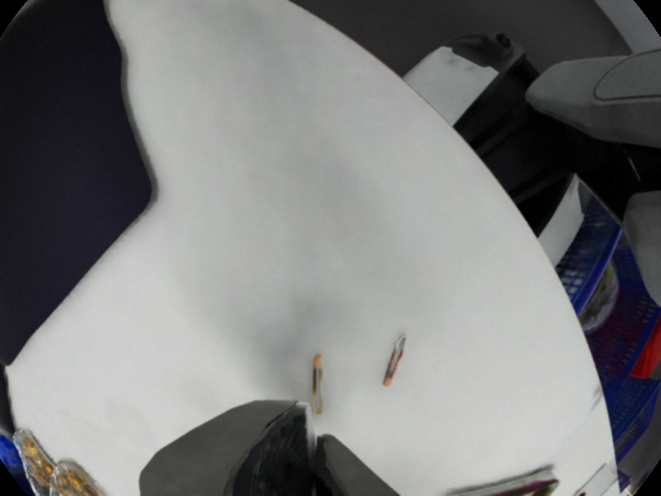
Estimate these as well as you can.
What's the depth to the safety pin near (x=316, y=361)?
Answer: 3.6 inches
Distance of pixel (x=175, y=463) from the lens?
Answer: 1.0 inches
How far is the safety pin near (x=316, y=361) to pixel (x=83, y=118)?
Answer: 5.8 inches
